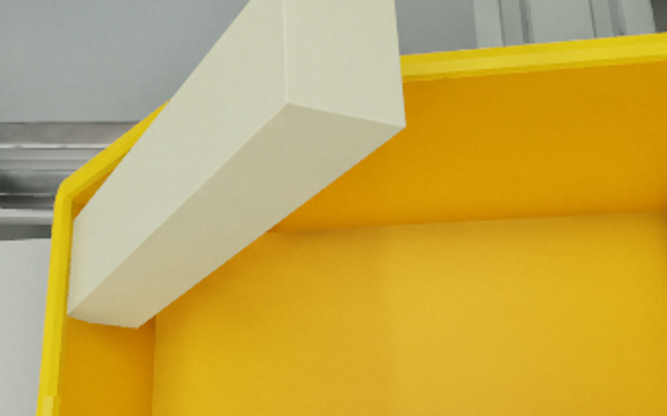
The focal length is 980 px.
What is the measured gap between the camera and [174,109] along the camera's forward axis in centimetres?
22.1

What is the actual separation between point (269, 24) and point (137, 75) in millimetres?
180

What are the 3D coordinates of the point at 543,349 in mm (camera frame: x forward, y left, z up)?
(306, -61, -41)

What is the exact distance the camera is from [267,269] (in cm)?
32.1

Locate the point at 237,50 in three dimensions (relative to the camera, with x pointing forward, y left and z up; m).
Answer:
(0.191, 0.019, 0.031)

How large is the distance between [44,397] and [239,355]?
66 mm

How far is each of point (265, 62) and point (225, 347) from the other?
0.505ft

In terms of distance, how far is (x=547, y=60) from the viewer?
0.760 ft

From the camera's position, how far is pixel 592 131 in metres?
0.265

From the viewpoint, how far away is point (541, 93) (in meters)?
0.244

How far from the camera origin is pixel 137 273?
0.249 m

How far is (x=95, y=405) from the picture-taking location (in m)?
0.286

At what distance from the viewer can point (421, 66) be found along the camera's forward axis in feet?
0.763

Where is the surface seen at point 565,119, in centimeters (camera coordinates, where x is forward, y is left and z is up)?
(25.7, -5.8, 2.3)

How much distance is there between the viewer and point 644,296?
0.310 m
